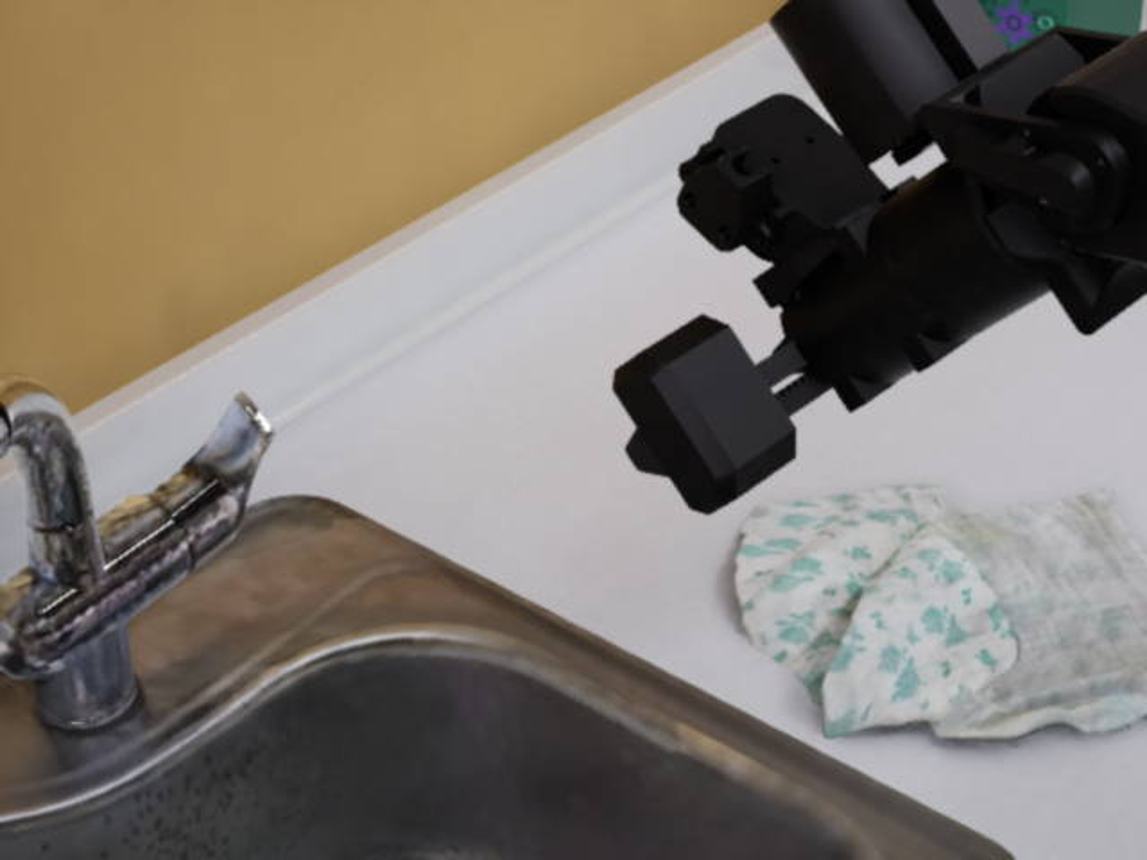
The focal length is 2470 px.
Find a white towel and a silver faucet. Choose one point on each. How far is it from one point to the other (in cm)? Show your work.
White towel: pixel (886, 620), depth ≈ 119.9 cm
Silver faucet: pixel (126, 565), depth ≈ 119.3 cm
Gap across the image ≈ 36.8 cm
Depth gap = 119.9 − 119.3 = 0.6 cm
Straight-line distance = √(gap across the image² + depth gap²) = √(36.8² + 0.6²) = 36.8 cm
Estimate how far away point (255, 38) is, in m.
1.33
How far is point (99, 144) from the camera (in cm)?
126.9
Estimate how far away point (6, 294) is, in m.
1.26
